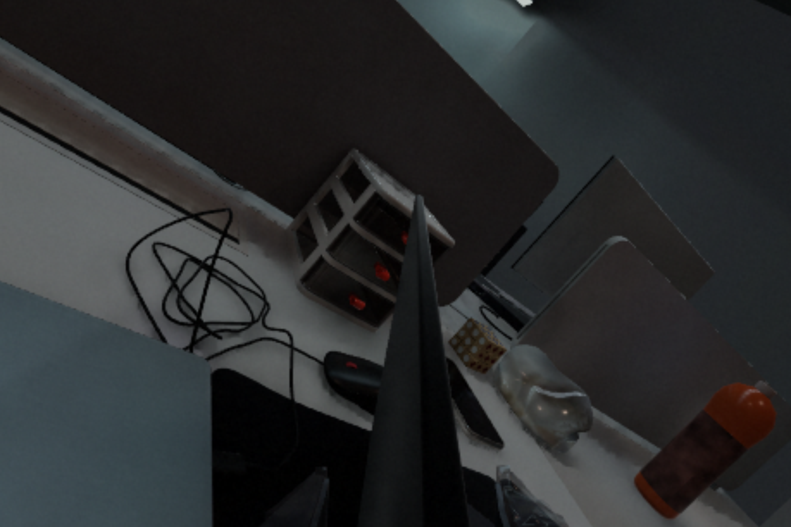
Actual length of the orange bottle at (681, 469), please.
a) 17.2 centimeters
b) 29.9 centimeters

b

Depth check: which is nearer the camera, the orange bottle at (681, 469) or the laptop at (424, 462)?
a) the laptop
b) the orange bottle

a

